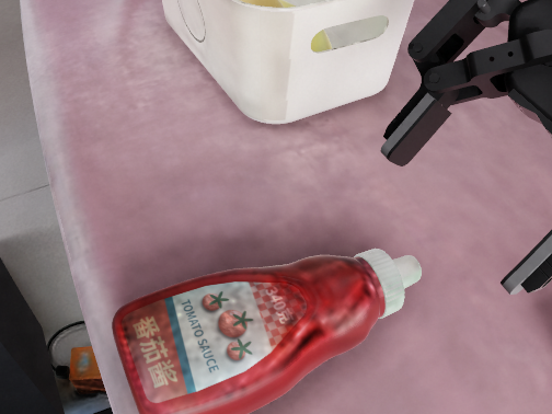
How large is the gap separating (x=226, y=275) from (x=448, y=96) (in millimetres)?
146

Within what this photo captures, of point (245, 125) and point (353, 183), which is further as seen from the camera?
point (245, 125)

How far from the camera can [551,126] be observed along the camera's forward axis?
21.3cm

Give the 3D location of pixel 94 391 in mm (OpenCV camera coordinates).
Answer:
(-350, 360, 985)

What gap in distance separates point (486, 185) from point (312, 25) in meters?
0.176

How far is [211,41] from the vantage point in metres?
0.417

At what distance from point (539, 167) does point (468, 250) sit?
120 millimetres

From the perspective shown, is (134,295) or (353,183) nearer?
(134,295)

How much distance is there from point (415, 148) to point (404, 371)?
125 millimetres

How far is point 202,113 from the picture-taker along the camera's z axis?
435 millimetres

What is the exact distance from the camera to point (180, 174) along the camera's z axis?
0.389 meters

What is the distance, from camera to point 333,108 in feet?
1.460

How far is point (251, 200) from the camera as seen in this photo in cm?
37.5

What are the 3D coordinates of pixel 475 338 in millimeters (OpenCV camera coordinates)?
(121, 79, 310)

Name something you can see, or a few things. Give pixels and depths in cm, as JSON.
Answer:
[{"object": "white basket", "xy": [357, 11], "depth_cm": 36.4}, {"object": "red ketchup bottle", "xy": [217, 365], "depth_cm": 25.3}]

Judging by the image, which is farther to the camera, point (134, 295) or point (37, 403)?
point (37, 403)

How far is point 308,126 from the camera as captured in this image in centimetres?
42.9

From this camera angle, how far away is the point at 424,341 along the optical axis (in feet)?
1.014
